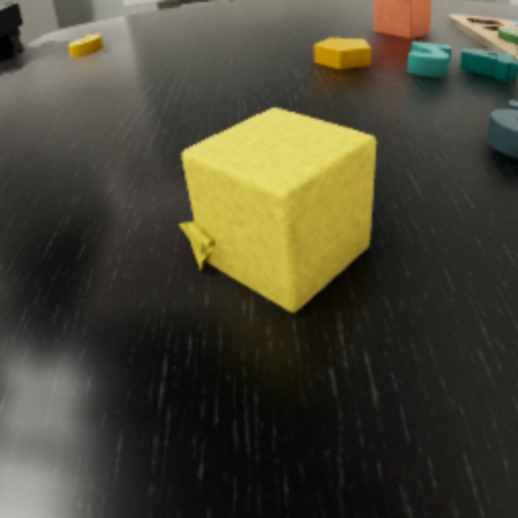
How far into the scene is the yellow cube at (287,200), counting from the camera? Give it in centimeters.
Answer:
9.1 centimetres
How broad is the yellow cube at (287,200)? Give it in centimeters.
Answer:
4.6 centimetres
